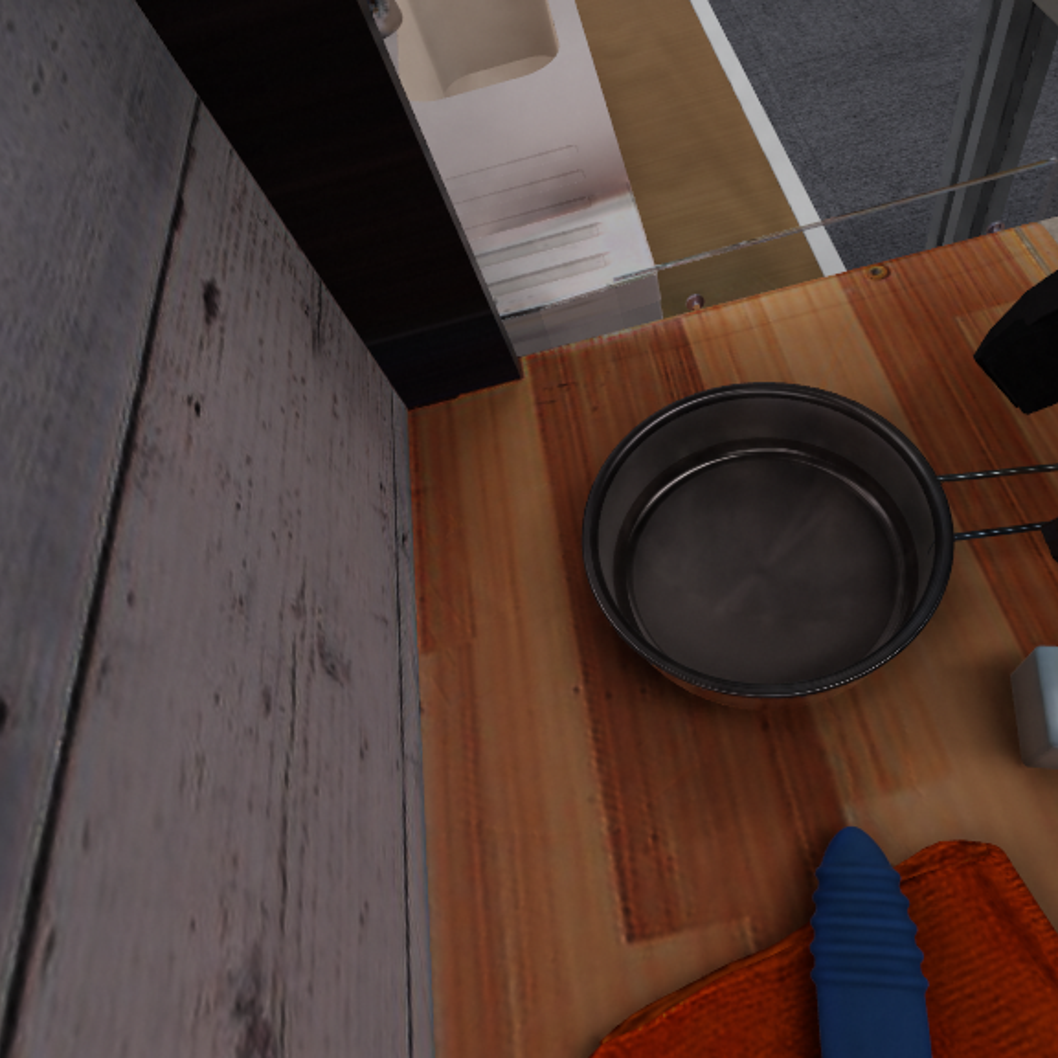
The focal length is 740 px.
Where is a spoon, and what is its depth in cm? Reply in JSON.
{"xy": [856, 915], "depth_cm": 16.4}
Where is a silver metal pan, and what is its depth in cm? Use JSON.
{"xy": [698, 533], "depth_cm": 23.6}
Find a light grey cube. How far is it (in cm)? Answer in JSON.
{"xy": [1051, 686], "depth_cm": 17.5}
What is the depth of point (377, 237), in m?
0.221
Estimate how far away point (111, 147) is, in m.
0.140
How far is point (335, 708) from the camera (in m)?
0.172
